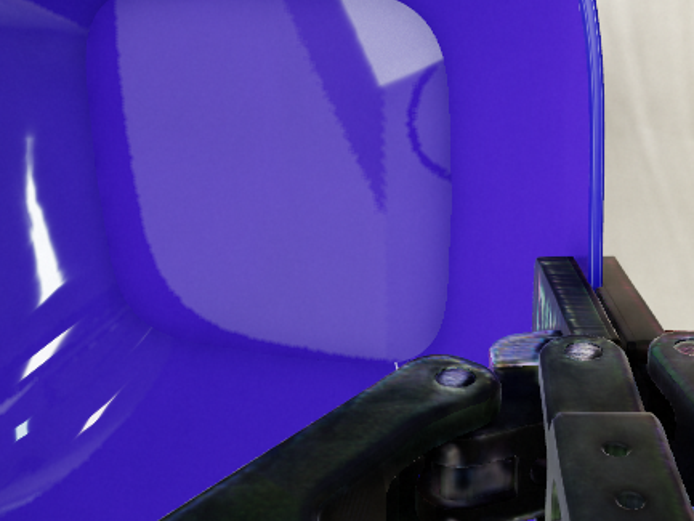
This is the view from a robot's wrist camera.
I want to know how far the surface at <215, 412> is from the surface at <298, 77>. Reply in plain English.
The distance of the surface at <215, 412> from the surface at <298, 77> is about 9.9 cm.
how much deeper in the frame is the surface at <298, 77> than the surface at <520, 412>
Reply in plain English.
Along the optical axis, the surface at <298, 77> lies beyond the surface at <520, 412> by 12.3 cm.
Depth to the surface at <388, 516>, please. Reply in plain English.
The picture puts the surface at <388, 516> at a depth of 12.0 cm.
